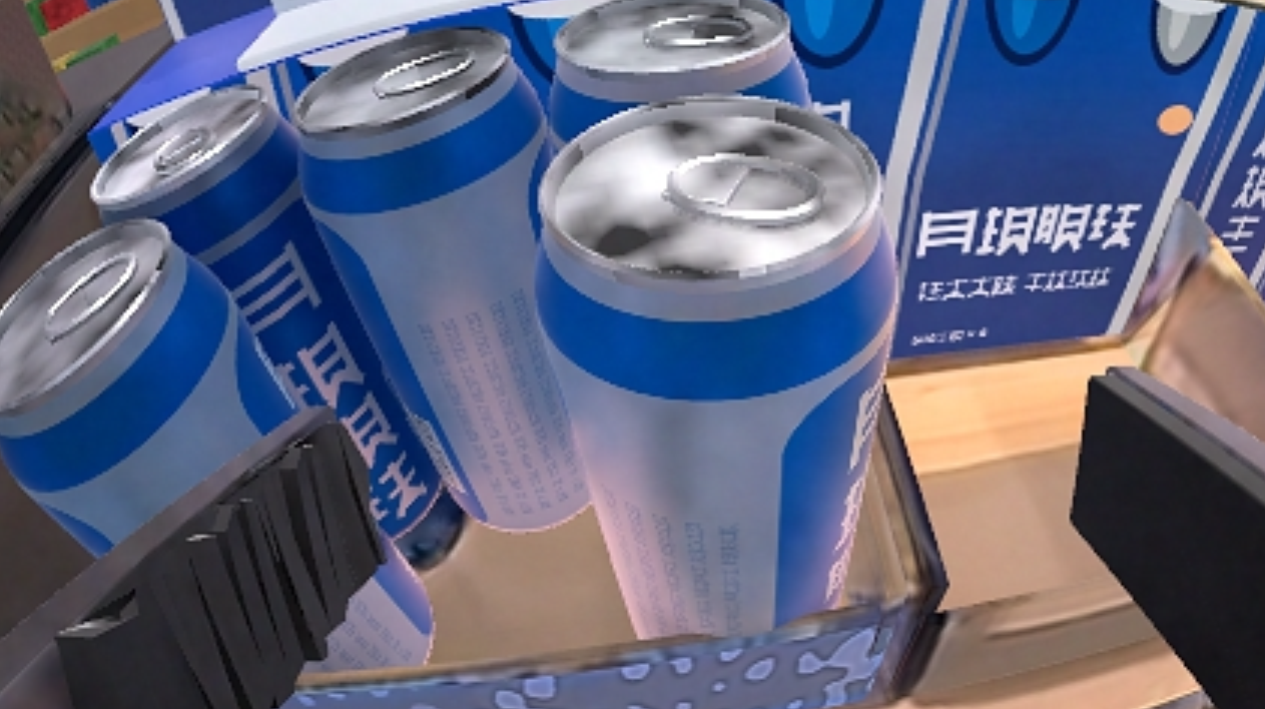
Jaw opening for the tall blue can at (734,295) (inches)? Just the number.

2.2

